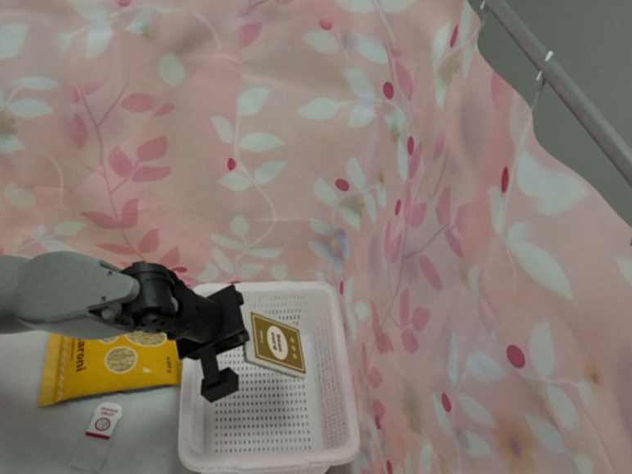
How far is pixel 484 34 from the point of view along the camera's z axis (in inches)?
95.13

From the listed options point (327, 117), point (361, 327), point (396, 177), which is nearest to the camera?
point (396, 177)

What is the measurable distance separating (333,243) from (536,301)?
64.4cm

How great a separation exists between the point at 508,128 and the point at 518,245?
10.8 cm

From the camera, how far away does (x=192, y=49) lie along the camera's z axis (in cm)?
97.9

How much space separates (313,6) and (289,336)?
483 mm

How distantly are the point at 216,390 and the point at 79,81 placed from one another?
45.8 cm

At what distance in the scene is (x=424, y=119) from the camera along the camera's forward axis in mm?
865

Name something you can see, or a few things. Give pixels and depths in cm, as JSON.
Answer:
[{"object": "bean curd package", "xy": [273, 335], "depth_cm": 106.5}, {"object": "white plastic basket", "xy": [191, 423], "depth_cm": 104.1}]

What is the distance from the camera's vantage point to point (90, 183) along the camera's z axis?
1.10 meters

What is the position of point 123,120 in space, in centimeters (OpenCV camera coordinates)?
(-27.7, -16.8, 103.9)

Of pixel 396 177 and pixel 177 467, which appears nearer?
pixel 396 177

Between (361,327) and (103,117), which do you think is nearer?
(103,117)

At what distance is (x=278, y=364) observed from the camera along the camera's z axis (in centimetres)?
103.3

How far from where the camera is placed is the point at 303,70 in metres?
0.99

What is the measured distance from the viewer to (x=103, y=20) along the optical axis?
934mm

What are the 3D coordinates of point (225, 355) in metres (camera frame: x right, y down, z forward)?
(-0.160, 0.210, 1.260)

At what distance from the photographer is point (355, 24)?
36.61 inches
